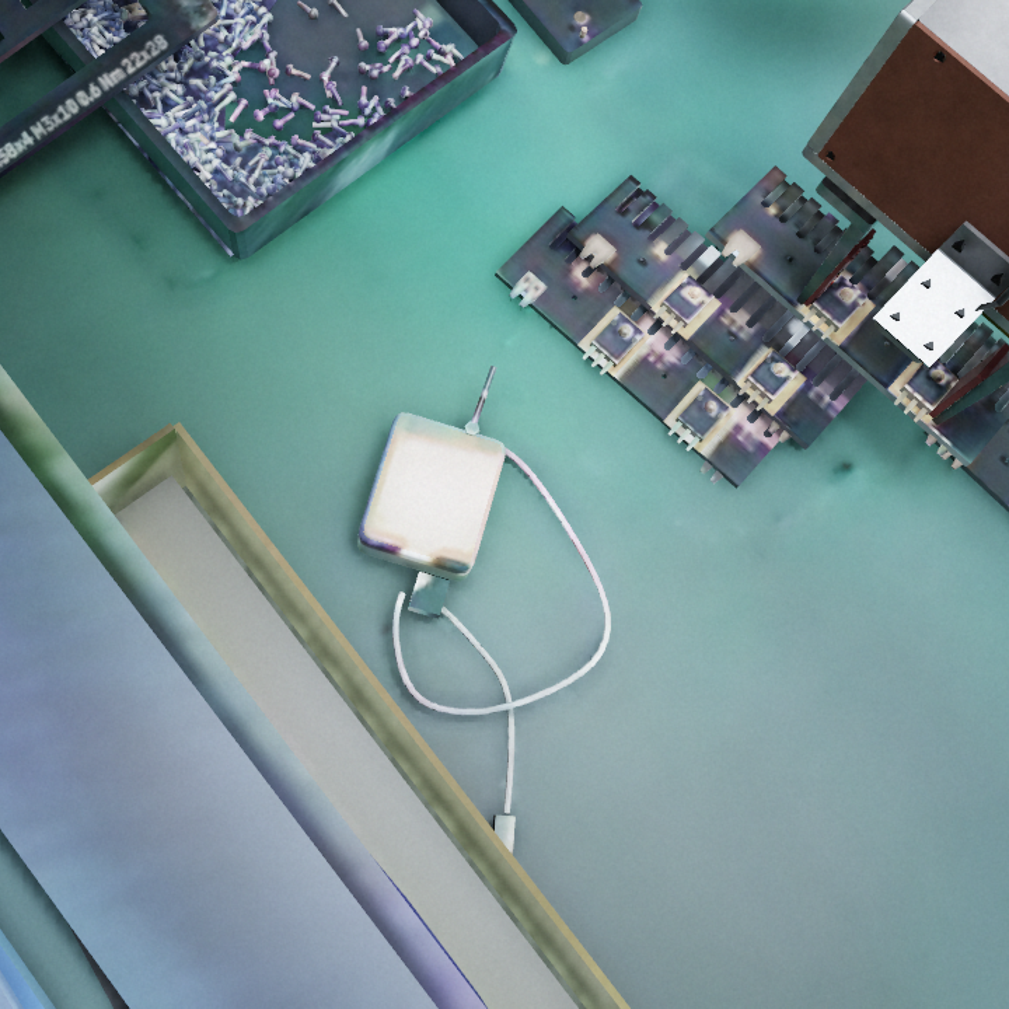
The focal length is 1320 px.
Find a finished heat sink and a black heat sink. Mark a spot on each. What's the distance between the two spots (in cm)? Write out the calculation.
Finished heat sink: at (756, 331), depth ≈ 63.2 cm
Black heat sink: at (613, 325), depth ≈ 62.4 cm
Offset in the image plane ≈ 6.9 cm
Depth offset = 63.2 − 62.4 = 0.8 cm
Straight-line distance = √(offset in the image plane² + depth offset²) = √(6.9² + 0.8²) = 6.9 cm
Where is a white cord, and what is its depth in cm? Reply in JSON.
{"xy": [517, 460], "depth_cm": 60.6}
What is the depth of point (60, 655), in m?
0.27
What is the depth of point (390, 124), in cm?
61.1
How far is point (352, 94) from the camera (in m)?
0.65
